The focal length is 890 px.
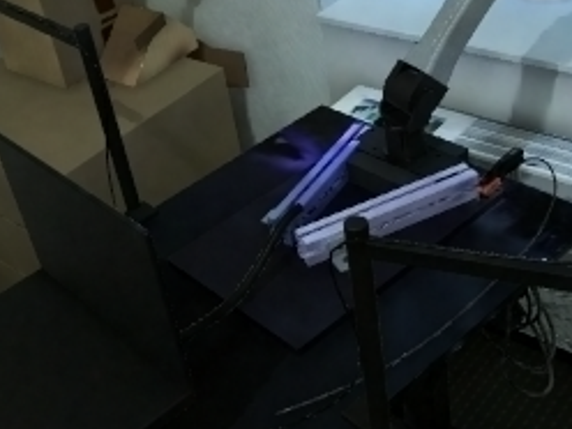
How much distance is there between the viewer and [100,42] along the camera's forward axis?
7.252 ft

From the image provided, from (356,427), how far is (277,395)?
0.119 meters

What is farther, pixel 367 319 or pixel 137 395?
pixel 137 395

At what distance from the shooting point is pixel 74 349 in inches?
44.04

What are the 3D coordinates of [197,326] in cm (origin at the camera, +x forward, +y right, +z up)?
(122.6, -12.4, -15.4)

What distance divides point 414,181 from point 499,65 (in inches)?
19.16

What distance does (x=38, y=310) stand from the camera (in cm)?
118.9

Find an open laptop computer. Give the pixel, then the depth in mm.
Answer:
(56,400), 1053 mm

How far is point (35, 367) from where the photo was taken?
1.101 meters

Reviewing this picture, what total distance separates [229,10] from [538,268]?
1488 millimetres

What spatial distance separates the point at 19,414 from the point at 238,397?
0.283 metres

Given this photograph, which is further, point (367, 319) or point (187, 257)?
point (187, 257)

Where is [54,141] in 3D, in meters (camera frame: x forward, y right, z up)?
(1.977, -0.527, 0.165)

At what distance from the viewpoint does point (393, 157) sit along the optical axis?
143.7 cm

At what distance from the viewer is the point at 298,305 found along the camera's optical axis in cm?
127.0

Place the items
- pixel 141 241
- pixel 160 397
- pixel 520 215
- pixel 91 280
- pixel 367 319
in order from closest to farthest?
pixel 141 241, pixel 367 319, pixel 160 397, pixel 91 280, pixel 520 215

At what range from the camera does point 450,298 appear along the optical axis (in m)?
1.263

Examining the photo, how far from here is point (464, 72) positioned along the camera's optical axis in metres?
1.827
